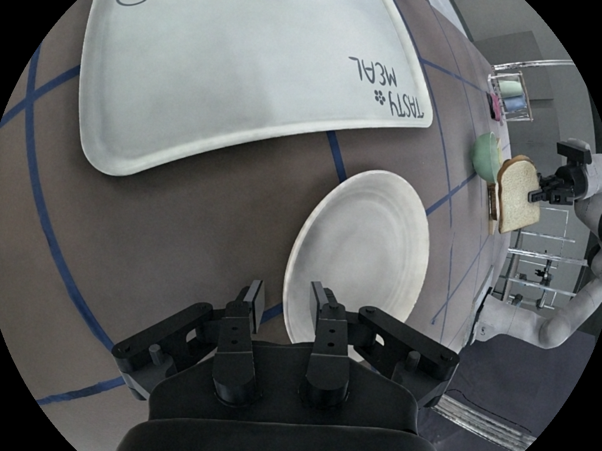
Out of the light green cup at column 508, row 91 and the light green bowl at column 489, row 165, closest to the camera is the light green bowl.
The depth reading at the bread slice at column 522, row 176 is 24 centimetres.
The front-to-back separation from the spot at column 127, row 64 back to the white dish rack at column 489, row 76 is 47 centimetres.
